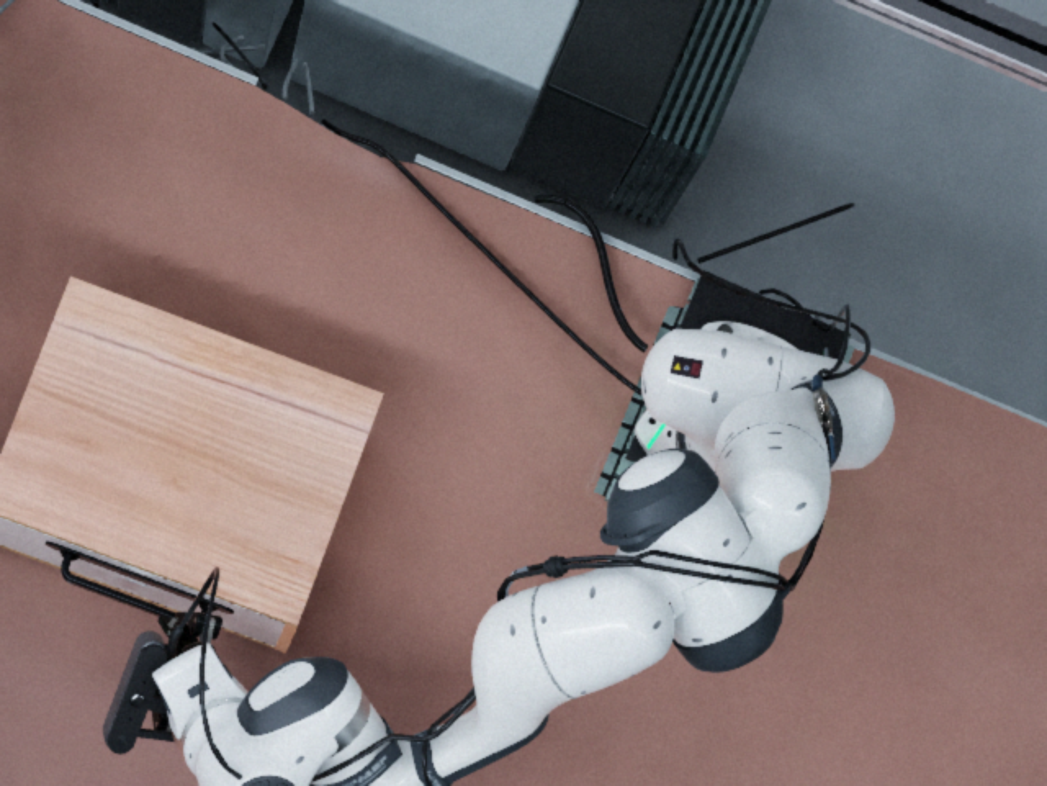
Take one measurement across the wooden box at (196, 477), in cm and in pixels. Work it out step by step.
Real size ≈ 34.3 cm
Opposite edges: (18, 410), (333, 528)
Size in pixels = sqrt((333 - 18)^2 + (528 - 410)^2) = 336 px
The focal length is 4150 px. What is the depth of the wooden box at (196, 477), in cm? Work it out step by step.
Depth = focal length * real size / size in pixels = 4150 * 34.3 / 336 = 423.6 cm
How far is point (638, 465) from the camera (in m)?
3.86
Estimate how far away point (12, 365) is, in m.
4.45
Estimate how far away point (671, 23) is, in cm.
498.3
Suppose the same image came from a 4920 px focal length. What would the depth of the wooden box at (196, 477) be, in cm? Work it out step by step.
Depth = focal length * real size / size in pixels = 4920 * 34.3 / 336 = 502.2 cm
